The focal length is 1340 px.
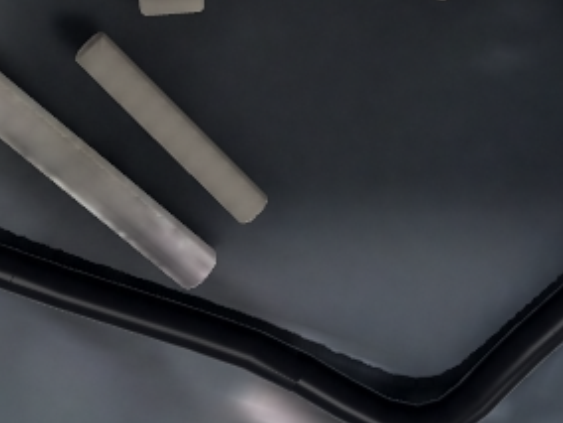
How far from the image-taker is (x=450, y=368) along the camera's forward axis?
171mm

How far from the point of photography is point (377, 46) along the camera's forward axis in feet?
0.50

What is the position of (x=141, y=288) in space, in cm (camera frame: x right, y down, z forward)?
(-1.7, 1.0, 16.5)

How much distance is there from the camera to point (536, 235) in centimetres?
16.4

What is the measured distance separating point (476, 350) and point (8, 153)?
2.47 inches

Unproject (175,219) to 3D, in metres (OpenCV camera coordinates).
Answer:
(-0.013, 0.001, 0.158)

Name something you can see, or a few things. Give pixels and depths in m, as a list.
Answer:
- long stick (38, 126): 0.150 m

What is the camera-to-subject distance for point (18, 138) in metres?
0.15

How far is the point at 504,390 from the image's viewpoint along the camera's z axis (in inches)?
6.53

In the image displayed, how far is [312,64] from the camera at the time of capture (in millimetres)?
154

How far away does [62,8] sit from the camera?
15.0 centimetres

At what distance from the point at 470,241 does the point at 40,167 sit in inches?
2.06

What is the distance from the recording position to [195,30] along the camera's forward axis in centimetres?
15.2
